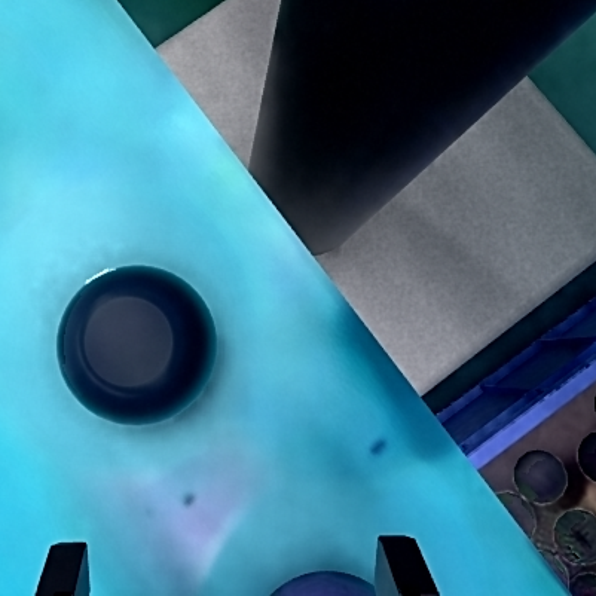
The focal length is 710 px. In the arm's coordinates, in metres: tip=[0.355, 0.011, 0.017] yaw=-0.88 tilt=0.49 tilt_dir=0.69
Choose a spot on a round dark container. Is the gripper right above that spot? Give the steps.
Round dark container: at (155, 324)
Where the gripper would land: (224, 491)
Gap right in the picture ≈ -0.024 m
Gap up in the picture ≈ 0.061 m
Picture right, in the arm's axes = (cos(yaw), sin(yaw)) = (cos(-0.88), sin(-0.88)) = (0.637, -0.771)
Picture up, in the arm's axes = (-sin(yaw), cos(yaw)) = (0.771, 0.637)
Move = gap right × picture right + gap up × picture up = -0.024 × (0.637, -0.771) + 0.061 × (0.771, 0.637) = (0.032, 0.057) m
Goal = tip + move = (0.355, 0.011) + (0.032, 0.057) = (0.387, 0.068) m
Distance to move = √(0.032² + 0.057²) = 0.065 m
Lined up (within 0.02 m)? 0.065 ≥ 0.02, so no
